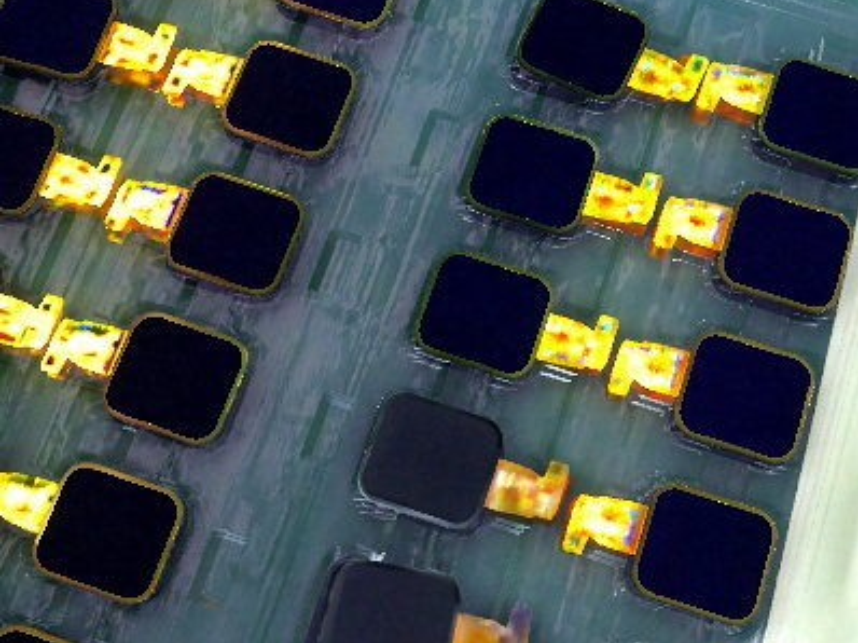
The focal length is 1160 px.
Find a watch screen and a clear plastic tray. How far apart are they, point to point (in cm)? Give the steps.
Watch screen: pixel (779, 240), depth ~ 37.8 cm
Clear plastic tray: pixel (244, 501), depth ~ 35.5 cm
Offset in the image plane ~ 18.7 cm
Depth offset = 37.8 - 35.5 = 2.3 cm
Total distance = sqrt(offset in the image plane**2 + depth offset**2) = sqrt(18.7**2 + 2.3**2) = 18.8 cm
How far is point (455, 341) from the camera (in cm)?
36.9
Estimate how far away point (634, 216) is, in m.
0.381
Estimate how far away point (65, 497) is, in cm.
35.5
